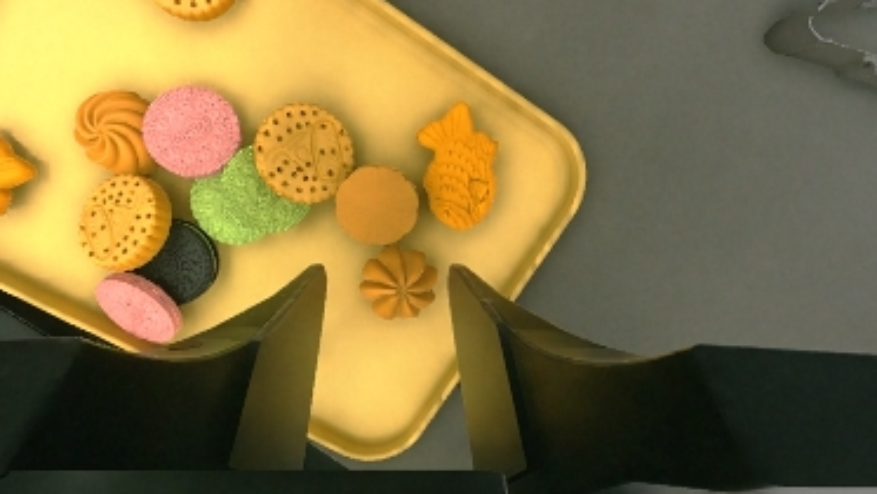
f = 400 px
(1) How far apart are the fingertips and the pink round cookie at (x=121, y=292)?
Solution: 6 inches.
(2) Horizontal alignment with the surface at (x=191, y=257) requires moving which way, left or right?
Solution: Left.
(3) How much further along its pointing direction must the tool tip go to reach the level of the orange scalloped cookie at (x=393, y=285)?
Solution: 1 inch.
(4) So if I just push forward from here, do I pass within 1.4 inches of the orange scalloped cookie at (x=393, y=285)? Answer yes or no.
Solution: No.
(5) fingertips to the round cookie at (x=375, y=215) under 4.1 inches? Answer yes or no.
Solution: Yes.
